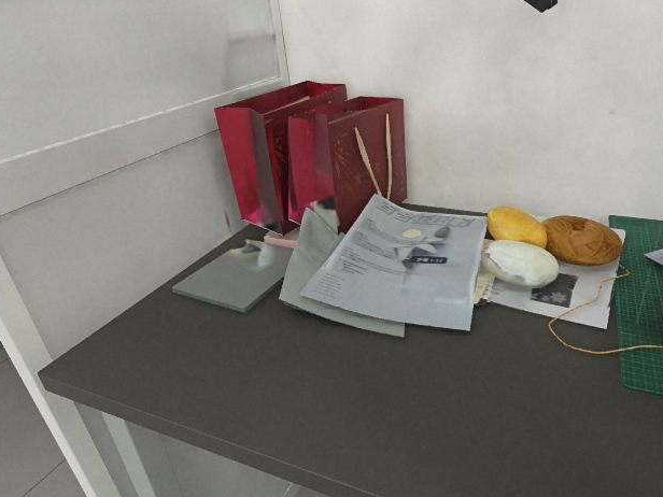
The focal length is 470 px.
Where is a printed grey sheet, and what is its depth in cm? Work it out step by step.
Pixel: (380, 285)
Opposite edges: (336, 247), (477, 276)
Size in the image = sqrt((477 - 336)^2 + (276 - 247)^2) = 144 px
Real size: about 20.9 cm
Depth = focal length * real size / size in the image = 470 * 20.9 / 144 = 68.2 cm
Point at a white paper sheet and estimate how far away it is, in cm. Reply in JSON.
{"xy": [558, 297], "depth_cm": 63.2}
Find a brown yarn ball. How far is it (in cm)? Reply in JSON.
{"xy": [600, 242], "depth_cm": 67.3}
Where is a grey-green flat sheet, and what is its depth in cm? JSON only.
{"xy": [322, 244], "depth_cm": 72.0}
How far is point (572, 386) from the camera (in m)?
0.493
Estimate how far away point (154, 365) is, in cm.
54.9
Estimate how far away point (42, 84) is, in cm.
52.7
